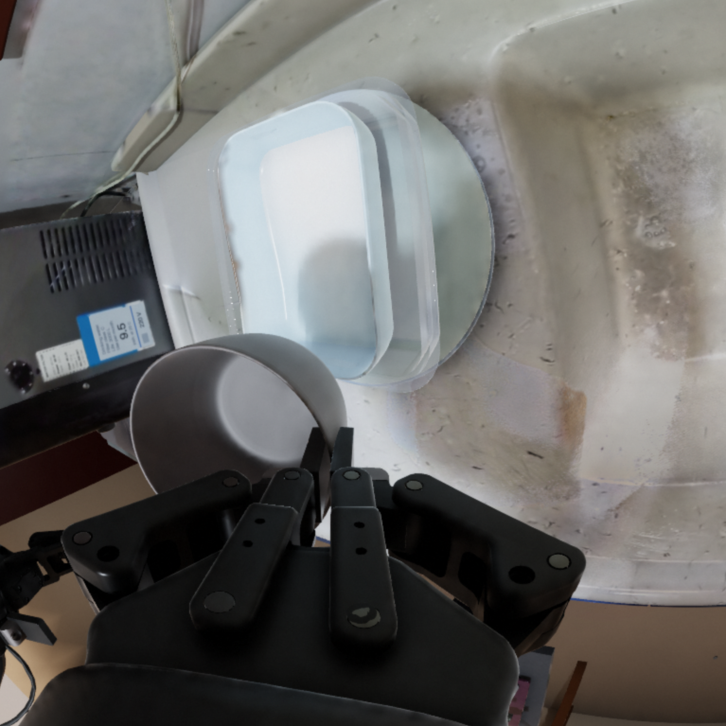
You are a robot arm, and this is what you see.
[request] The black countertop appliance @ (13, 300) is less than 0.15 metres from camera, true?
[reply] Nope.
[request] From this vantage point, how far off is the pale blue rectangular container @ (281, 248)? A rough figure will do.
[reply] 34 centimetres.
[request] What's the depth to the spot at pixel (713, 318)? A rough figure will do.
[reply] 26 centimetres.
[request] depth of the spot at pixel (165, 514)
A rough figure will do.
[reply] 9 centimetres.
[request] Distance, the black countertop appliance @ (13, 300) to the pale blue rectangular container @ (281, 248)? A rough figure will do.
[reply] 37 centimetres.
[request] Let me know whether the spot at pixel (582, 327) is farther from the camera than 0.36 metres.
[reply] Nope.
